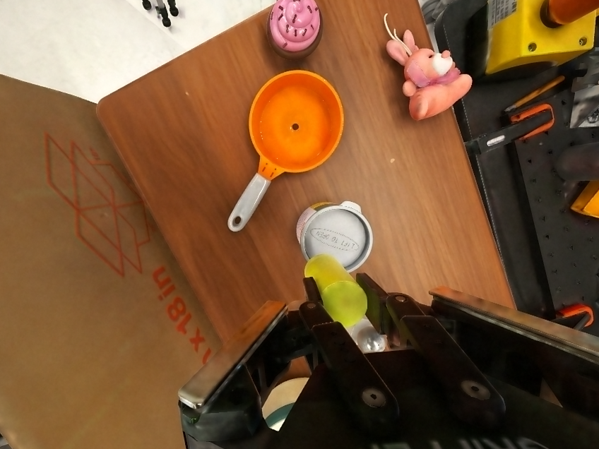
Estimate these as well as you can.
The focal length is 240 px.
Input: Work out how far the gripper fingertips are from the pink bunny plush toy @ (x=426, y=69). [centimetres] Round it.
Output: 22cm
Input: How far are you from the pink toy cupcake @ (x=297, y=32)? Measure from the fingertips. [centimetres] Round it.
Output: 21cm
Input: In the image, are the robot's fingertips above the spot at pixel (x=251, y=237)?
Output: no
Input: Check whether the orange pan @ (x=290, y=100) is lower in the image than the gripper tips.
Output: no
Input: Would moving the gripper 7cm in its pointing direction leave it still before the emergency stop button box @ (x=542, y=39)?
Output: yes
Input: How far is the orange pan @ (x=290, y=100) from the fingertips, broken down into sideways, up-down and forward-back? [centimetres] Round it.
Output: left 2cm / up 15cm / forward 12cm
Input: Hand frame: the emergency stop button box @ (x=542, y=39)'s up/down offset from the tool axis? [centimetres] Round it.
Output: up 21cm
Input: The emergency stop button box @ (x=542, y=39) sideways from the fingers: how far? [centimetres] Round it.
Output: right 22cm
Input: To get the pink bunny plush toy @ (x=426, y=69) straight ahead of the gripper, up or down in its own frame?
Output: up
